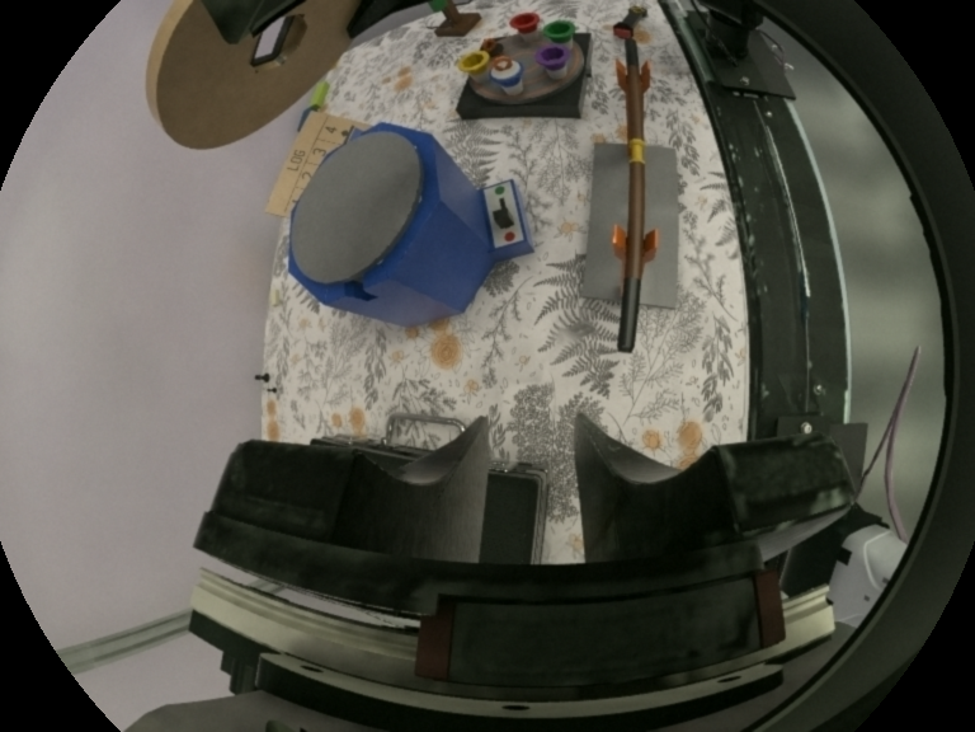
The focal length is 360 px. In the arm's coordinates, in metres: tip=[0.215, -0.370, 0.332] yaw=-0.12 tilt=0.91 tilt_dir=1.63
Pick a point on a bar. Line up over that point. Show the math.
Bar: pixel (631, 313)
Going straight down, the gripper lands at: (582, 395)
Gap right in the image ≈ 0.048 m
Gap up in the image ≈ 0.055 m
Image right, in the arm's axes = (cos(yaw), sin(yaw)) = (cos(-0.12), sin(-0.12)) = (0.993, -0.120)
Image up, in the arm's axes = (-sin(yaw), cos(yaw)) = (0.120, 0.993)
Move = gap right * image right + gap up * image up = 0.048 * (0.993, -0.120) + 0.055 * (0.120, 0.993) = (0.054, 0.049) m
Goal = tip + move = (0.215, -0.370) + (0.054, 0.049) = (0.269, -0.321) m
Distance to move = sqrt(0.054^2 + 0.049^2) = 0.073 m
Lined up before moving (within 0.02 m)? 0.073 >= 0.02, so no
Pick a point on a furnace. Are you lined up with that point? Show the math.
Furnace: pixel (451, 258)
Going straight down, the gripper lands at: (582, 395)
Gap right in the image ≈ -0.107 m
Gap up in the image ≈ 0.132 m
Image right, in the arm's axes = (cos(yaw), sin(yaw)) = (cos(-0.12), sin(-0.12)) = (0.993, -0.120)
Image up, in the arm's axes = (-sin(yaw), cos(yaw)) = (0.120, 0.993)
Move = gap right * image right + gap up * image up = -0.107 * (0.993, -0.120) + 0.132 * (0.120, 0.993) = (-0.090, 0.144) m
Goal = tip + move = (0.215, -0.370) + (-0.090, 0.144) = (0.125, -0.226) m
Distance to move = sqrt((-0.090)^2 + 0.144^2) = 0.170 m
Lined up (within 0.02 m)? 0.170 >= 0.02, so no
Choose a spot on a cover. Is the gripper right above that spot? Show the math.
Cover: pixel (347, 186)
Going straight down, the gripper lands at: (582, 395)
Gap right in the image ≈ -0.185 m
Gap up in the image ≈ 0.201 m
Image right, in the arm's axes = (cos(yaw), sin(yaw)) = (cos(-0.12), sin(-0.12)) = (0.993, -0.120)
Image up, in the arm's axes = (-sin(yaw), cos(yaw)) = (0.120, 0.993)
Move = gap right * image right + gap up * image up = -0.185 * (0.993, -0.120) + 0.201 * (0.120, 0.993) = (-0.160, 0.222) m
Goal = tip + move = (0.215, -0.370) + (-0.160, 0.222) = (0.055, -0.148) m
Distance to move = sqrt((-0.160)^2 + 0.222^2) = 0.274 m
Lined up (within 0.02 m)? 0.274 >= 0.02, so no
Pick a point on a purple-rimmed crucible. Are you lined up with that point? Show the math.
Purple-rimmed crucible: pixel (557, 69)
Going straight down, the gripper lands at: (582, 395)
Gap right in the image ≈ 0.018 m, ignoring height (the point only appears left of the landing spot because of the viewpoint)
Gap up in the image ≈ 0.397 m
Image right, in the arm's axes = (cos(yaw), sin(yaw)) = (cos(-0.12), sin(-0.12)) = (0.993, -0.120)
Image up, in the arm's axes = (-sin(yaw), cos(yaw)) = (0.120, 0.993)
Move = gap right * image right + gap up * image up = 0.018 * (0.993, -0.120) + 0.397 * (0.120, 0.993) = (0.066, 0.392) m
Goal = tip + move = (0.215, -0.370) + (0.066, 0.392) = (0.281, 0.022) m
Distance to move = sqrt(0.066^2 + 0.392^2) = 0.398 m
Lined up (within 0.02 m)? 0.398 >= 0.02, so no
